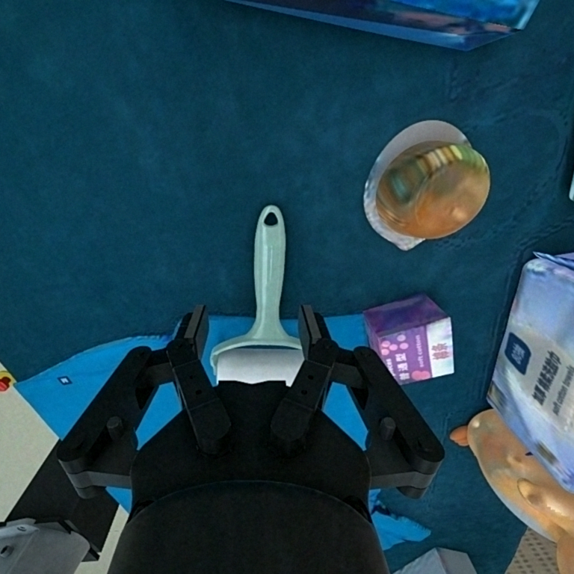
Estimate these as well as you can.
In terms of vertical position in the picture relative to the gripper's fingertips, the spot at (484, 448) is further down.
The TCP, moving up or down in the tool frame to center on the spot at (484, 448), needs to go 225 mm down.
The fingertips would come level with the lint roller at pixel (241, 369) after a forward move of 51 mm.
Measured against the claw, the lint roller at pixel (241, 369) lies left.
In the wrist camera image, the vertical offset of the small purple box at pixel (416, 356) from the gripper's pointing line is 76 mm down.
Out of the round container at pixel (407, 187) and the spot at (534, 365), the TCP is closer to the round container at pixel (407, 187).
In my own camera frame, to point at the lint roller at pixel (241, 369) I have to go down.
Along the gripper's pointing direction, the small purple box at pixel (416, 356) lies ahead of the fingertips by 44 mm.
